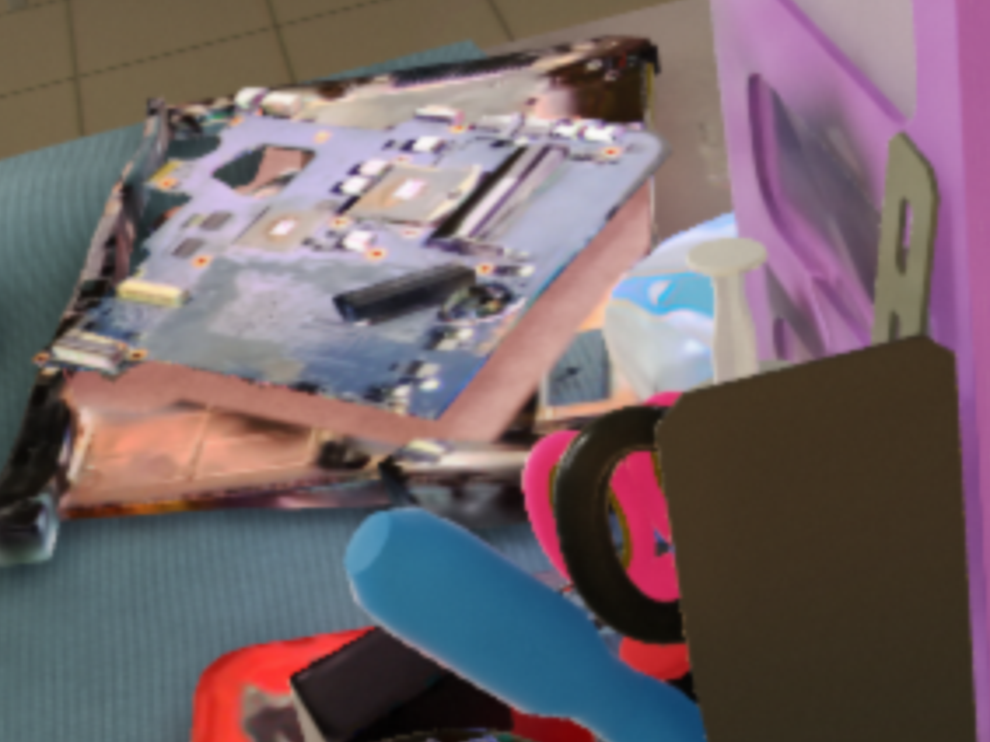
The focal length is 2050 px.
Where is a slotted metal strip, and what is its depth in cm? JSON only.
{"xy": [918, 173], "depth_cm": 38.3}
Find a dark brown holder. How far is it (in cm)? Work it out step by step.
Position in the image: (830, 530)
Opposite edges: (703, 718), (975, 703)
Apparent size = √((975 − 703)² + (718 − 703)²) = 272 px
Real size ≈ 5.8 cm
Distance from the camera = focal length × real size ÷ apparent size = 2050 × 5.8 ÷ 272 = 43.7 cm
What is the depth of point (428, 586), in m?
0.400
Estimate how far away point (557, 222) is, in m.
0.786
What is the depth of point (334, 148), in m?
0.879
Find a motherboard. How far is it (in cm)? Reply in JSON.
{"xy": [306, 267], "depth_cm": 80.3}
